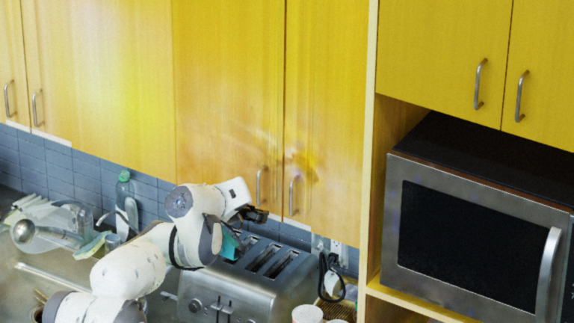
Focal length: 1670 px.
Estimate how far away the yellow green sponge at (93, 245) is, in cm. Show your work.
True size ≈ 12.7 cm
Endpoints: (76, 260), (111, 230)
Apparent size = √((111 − 76)² + (260 − 230)²) = 46 px
Depth = focal length × true size / apparent size = 1670 × 12.7 / 46 = 461.1 cm
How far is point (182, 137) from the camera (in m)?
4.026
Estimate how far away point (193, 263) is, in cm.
358.0
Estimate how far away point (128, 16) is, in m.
3.935
